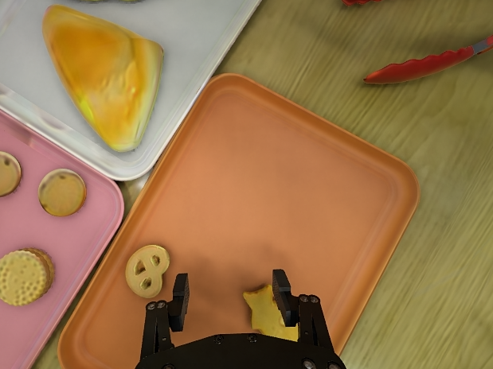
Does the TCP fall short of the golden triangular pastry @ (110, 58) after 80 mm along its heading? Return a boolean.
false
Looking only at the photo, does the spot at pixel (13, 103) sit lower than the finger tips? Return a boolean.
False.
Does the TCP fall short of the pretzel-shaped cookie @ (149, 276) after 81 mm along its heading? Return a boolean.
false
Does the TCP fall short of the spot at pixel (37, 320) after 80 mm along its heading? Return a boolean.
false
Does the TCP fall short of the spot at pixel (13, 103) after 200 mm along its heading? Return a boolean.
false
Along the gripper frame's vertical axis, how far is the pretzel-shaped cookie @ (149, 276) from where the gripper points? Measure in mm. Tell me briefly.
Go 22 mm down.
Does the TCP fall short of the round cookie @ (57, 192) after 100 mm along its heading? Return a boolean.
false
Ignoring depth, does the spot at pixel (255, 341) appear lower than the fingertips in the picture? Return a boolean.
True.
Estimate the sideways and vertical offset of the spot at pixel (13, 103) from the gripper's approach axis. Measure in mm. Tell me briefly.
Move 199 mm left and 126 mm up.
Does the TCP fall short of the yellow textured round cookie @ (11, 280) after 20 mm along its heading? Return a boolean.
true
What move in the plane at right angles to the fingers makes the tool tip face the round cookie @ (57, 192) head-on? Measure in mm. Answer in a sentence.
The in-plane displacement between the gripper axis and the round cookie @ (57, 192) amounts to 153 mm left and 49 mm up.
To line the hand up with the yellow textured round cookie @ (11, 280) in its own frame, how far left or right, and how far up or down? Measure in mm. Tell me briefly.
The gripper should go 188 mm left and 23 mm down.
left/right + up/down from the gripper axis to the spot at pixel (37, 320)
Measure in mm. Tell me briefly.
It's 174 mm left and 66 mm down.
